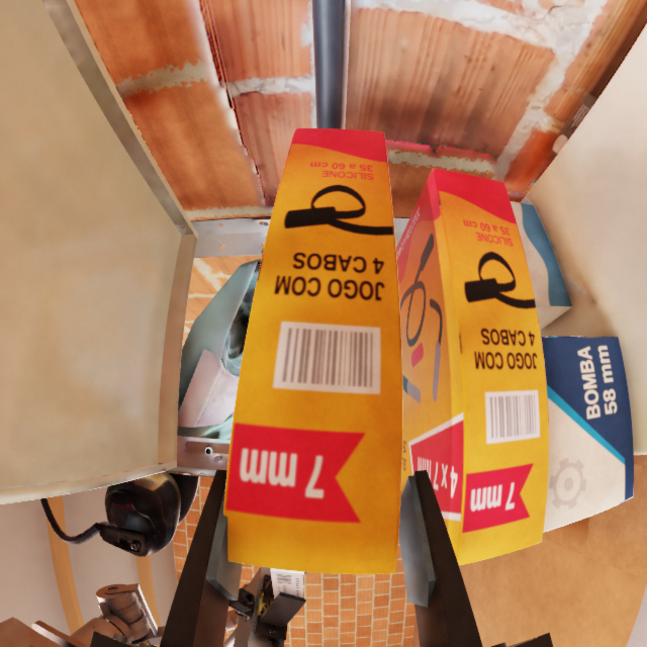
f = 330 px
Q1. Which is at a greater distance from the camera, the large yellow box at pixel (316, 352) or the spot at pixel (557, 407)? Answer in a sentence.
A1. The spot at pixel (557, 407) is the farther one.

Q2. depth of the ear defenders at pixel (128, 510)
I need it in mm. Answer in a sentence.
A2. It's about 240 mm away.

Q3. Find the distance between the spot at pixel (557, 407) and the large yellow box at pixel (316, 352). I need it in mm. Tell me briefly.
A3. Looks like 155 mm.

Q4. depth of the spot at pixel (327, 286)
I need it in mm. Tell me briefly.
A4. Looks like 119 mm.

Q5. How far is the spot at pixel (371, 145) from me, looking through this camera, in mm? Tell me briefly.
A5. About 164 mm.

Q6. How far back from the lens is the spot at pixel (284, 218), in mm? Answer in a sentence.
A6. It's about 135 mm away.

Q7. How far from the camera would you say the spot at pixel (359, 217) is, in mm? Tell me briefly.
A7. Around 136 mm.

